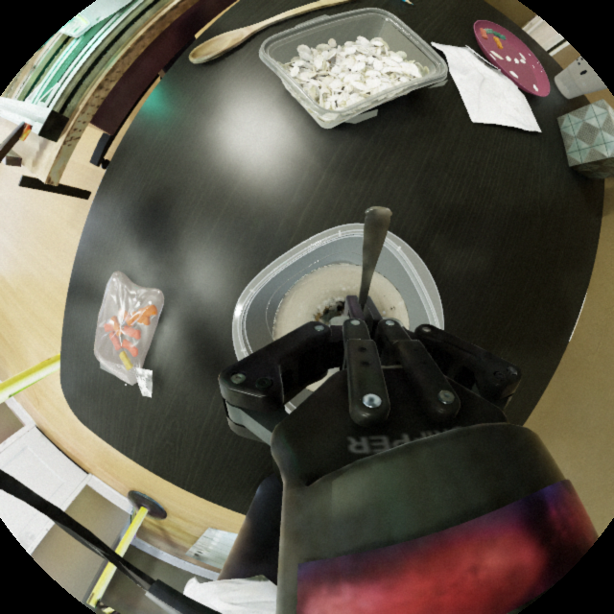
1. Under 0.2 metres from the camera, the metal spoon at (374, 245)? Return a boolean.
True
2. Which object has the greater depth, pixel (235, 507) or the wooden spoon at (215, 49)? Tell me briefly.
Pixel (235, 507).
3. What's the spatial distance between pixel (316, 356) and the wooden spoon at (215, 49)? Tell me briefly.
Around 0.403 metres, point to point.
4. Looking at this photo, what's the depth of pixel (316, 356)? Answer in a sentence.
Pixel (316, 356) sits about 0.118 metres away.
